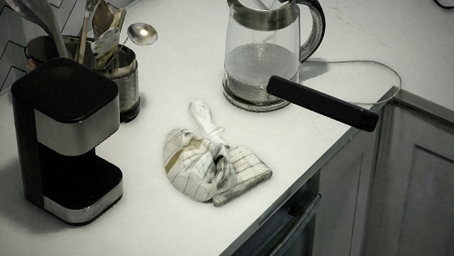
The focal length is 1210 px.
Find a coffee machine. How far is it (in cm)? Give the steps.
Position in the image: (62, 136)
Opposite edges: (63, 57), (71, 226)
Span in pixels = √((71 - 63)² + (226 - 57)²) = 169 px
Physical span ≈ 30.6 cm
Distance from the camera = focal length · physical span / span in pixels = 1210 · 30.6 / 169 = 219.1 cm
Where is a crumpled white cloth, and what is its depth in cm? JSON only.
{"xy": [198, 113], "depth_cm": 245.7}
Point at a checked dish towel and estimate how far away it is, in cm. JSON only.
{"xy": [195, 168], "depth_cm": 228.4}
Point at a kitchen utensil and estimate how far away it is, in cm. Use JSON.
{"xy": [46, 8], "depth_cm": 236.9}
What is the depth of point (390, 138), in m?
2.668
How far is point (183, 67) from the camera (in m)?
2.603
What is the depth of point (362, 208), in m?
2.743
